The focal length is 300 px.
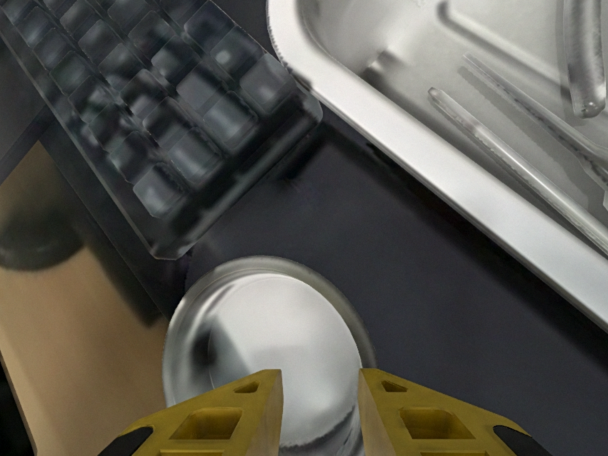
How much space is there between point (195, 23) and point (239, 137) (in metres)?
0.052

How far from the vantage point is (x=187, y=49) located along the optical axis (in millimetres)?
119

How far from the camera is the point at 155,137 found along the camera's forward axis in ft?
0.382

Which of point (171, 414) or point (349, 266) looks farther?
point (349, 266)

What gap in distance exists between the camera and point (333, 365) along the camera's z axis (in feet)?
0.365

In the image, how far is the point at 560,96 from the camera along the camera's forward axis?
3.75 inches

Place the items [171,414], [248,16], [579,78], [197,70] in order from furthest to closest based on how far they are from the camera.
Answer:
1. [248,16]
2. [197,70]
3. [579,78]
4. [171,414]

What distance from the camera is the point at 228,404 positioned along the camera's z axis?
6.6 centimetres

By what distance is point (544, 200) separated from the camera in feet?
0.310

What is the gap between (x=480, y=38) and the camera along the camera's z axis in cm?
10.4

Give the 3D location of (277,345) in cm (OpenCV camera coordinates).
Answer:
(-1.0, 4.6, 11.9)

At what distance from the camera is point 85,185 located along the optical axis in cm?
16.5

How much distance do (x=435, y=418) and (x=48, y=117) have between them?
228 millimetres

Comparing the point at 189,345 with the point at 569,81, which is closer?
the point at 569,81

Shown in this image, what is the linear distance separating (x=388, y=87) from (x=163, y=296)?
0.436 ft

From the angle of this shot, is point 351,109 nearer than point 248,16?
Yes

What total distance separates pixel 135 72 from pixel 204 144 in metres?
0.051

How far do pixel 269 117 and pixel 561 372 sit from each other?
0.127 metres

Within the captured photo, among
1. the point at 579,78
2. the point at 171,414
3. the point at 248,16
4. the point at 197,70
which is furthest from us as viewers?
the point at 248,16

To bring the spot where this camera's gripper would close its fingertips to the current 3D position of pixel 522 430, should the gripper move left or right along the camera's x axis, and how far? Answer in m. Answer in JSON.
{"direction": "right", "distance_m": 0.035}

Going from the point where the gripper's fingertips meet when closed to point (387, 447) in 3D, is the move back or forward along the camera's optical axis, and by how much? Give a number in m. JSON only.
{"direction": "back", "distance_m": 0.032}

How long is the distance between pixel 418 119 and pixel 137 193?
0.108 m

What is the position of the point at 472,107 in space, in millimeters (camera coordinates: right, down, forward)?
(59, -42, 104)

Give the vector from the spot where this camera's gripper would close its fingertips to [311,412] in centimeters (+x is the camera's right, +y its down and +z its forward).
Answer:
(-0.2, 2.4, 2.6)

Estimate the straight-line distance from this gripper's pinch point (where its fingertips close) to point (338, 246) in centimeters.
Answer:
4.9

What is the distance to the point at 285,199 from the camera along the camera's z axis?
12.6 cm

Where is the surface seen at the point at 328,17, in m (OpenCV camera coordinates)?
(0.010, -0.083, 0.119)
